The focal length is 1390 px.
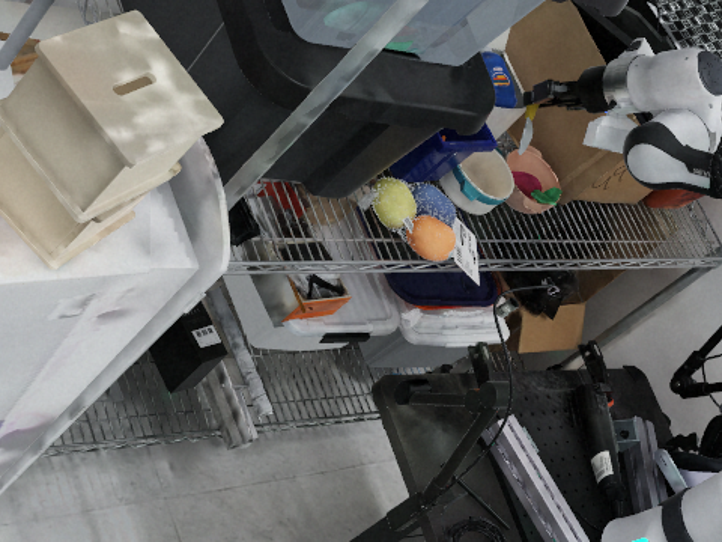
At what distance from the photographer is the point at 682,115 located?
207.1 centimetres

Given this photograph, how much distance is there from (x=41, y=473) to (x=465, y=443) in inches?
38.34

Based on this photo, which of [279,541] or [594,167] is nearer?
[594,167]

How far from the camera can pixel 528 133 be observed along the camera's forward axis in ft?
7.465

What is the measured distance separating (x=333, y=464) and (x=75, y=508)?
60.9 cm

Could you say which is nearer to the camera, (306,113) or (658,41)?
(306,113)

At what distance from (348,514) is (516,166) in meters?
0.827

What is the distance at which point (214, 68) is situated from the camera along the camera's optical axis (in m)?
1.849

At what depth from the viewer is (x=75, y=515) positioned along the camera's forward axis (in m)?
2.445

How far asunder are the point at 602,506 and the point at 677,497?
19.7 cm

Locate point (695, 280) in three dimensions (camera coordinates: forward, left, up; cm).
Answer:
(282.9, -68.6, -2.0)

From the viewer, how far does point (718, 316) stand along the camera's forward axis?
2.881 metres

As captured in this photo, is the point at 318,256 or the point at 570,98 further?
the point at 318,256

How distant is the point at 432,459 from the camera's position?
1910 millimetres

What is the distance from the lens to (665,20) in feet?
8.264

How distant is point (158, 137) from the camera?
4.914 feet

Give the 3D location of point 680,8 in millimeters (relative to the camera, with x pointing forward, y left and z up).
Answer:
(2553, -591, 485)

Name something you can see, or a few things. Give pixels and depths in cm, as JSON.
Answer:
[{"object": "wooden box", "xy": [143, 106], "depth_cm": 150.8}]
